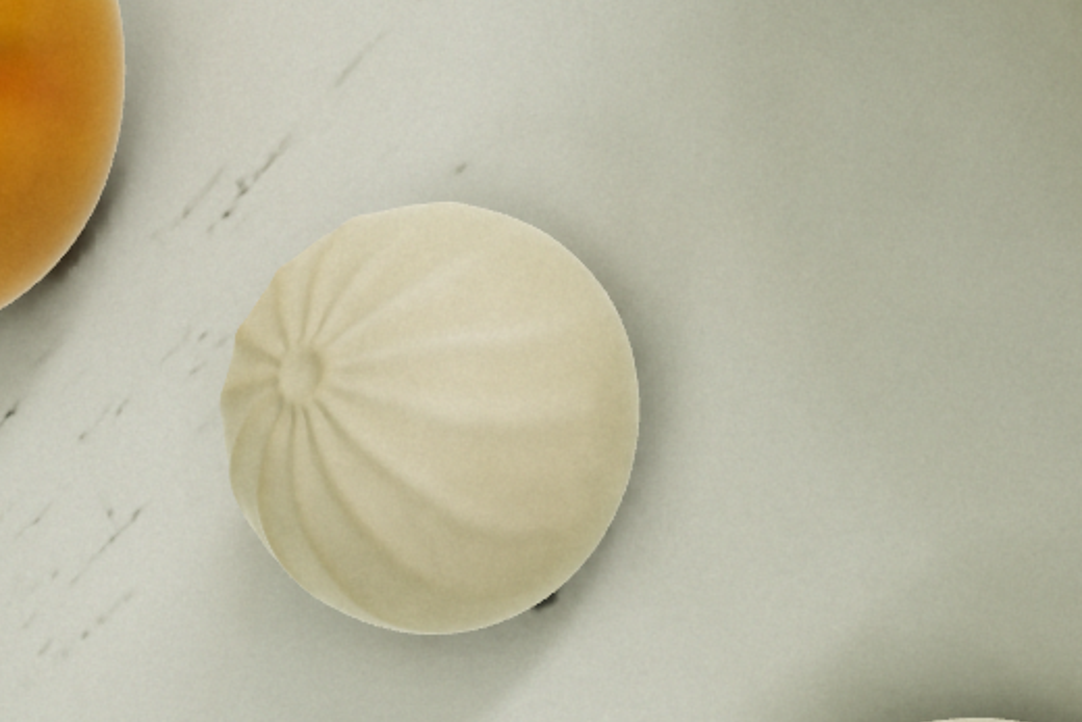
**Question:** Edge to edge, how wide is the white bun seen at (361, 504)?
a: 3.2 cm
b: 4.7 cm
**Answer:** b

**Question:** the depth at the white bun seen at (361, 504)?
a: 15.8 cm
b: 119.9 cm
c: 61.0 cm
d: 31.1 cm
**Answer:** a

